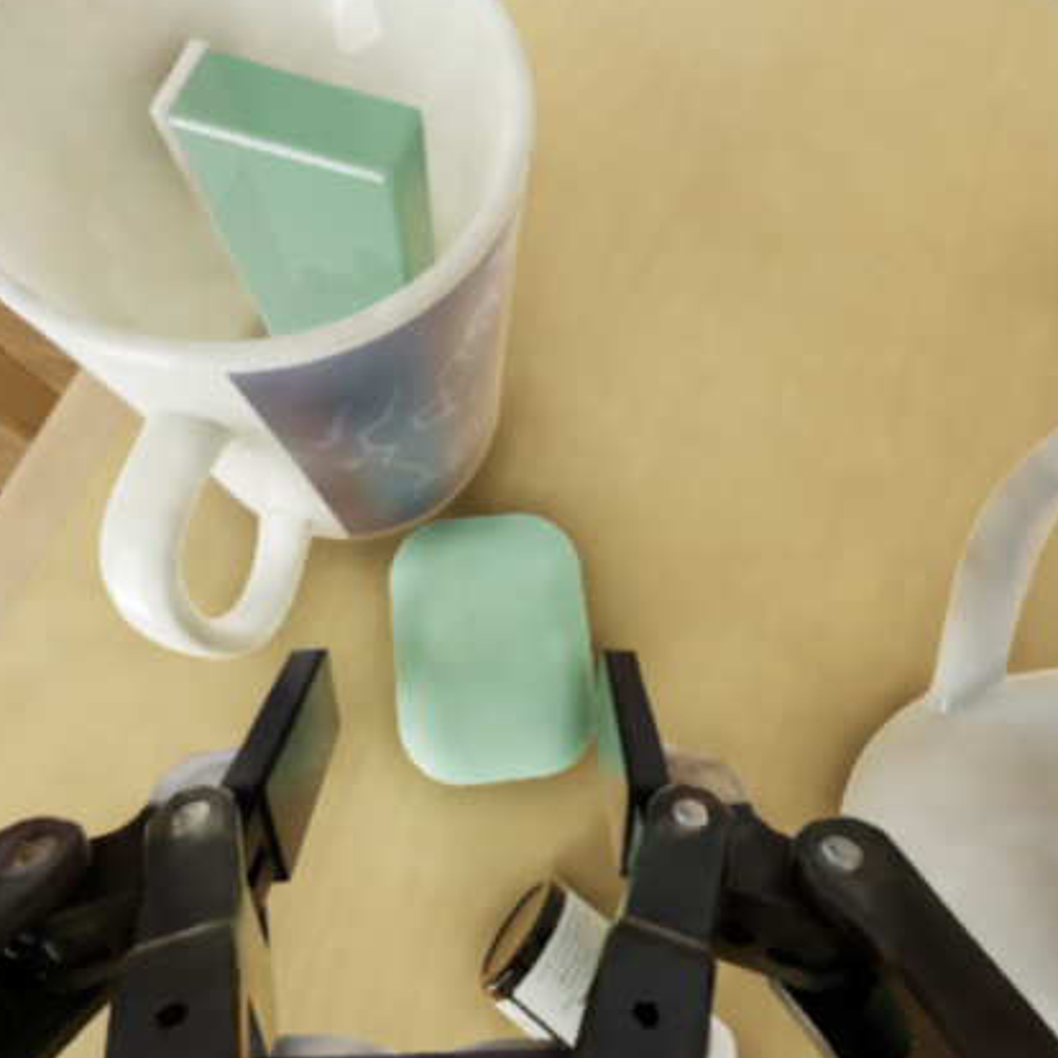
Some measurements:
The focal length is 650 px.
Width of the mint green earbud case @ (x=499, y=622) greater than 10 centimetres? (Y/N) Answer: N
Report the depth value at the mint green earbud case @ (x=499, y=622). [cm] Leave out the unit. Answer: 14.1
